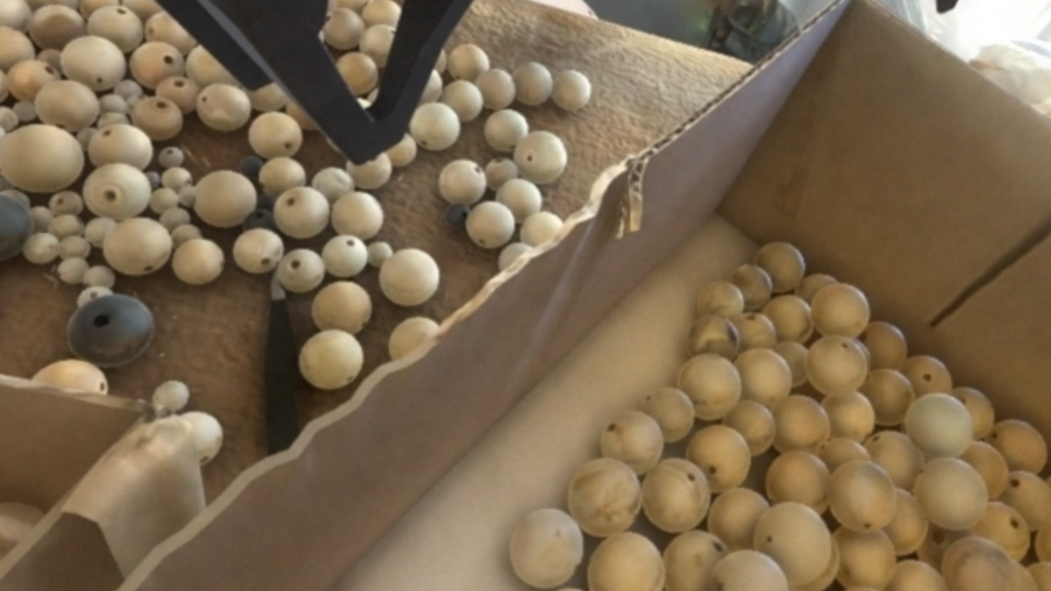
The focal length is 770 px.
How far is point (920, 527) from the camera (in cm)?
34.3
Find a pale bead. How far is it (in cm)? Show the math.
Position in the image: (46, 171)
Edge pixels: (41, 124), (41, 192)
Span in pixels = 192 - 124 = 68 px
True span ~ 2.9 cm
Depth = focal length * true span / span in pixels = 770 * 2.9 / 68 = 32.8 cm
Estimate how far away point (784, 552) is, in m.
0.293
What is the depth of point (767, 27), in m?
1.824
